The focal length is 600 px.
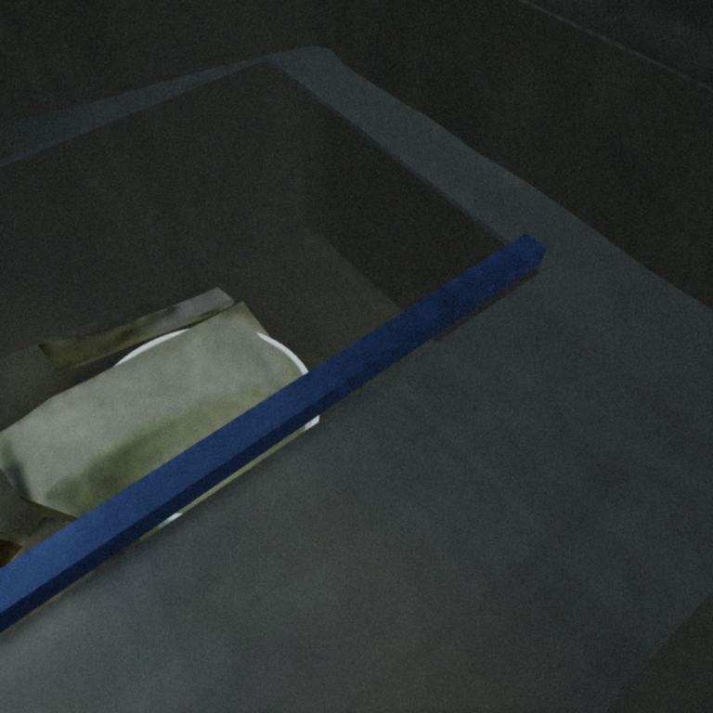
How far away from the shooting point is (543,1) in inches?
11.92

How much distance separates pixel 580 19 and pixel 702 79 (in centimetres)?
6.8

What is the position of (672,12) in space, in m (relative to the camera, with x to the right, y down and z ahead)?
(0.135, -0.147, 0.256)

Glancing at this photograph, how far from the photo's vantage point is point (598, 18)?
11.16 inches

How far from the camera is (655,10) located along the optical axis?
0.856ft

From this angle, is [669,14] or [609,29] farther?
[609,29]

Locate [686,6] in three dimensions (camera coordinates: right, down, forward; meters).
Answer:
(0.138, -0.146, 0.250)

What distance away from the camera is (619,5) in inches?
10.73

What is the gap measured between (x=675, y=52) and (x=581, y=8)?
0.053 m

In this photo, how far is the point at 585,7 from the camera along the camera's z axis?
11.28 inches

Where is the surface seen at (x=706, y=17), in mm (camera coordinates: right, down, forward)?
(144, -139, 246)

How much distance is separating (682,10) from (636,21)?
0.022 metres

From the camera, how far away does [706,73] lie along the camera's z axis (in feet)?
0.837

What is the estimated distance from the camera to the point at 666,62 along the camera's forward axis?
0.267 meters

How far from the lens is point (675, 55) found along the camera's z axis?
0.861ft

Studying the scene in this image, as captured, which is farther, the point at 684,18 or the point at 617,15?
the point at 617,15

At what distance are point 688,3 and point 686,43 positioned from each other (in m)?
0.015

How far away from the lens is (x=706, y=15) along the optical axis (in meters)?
0.246

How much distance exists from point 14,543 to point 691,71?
37.1 centimetres

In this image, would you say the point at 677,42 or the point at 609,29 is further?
the point at 609,29
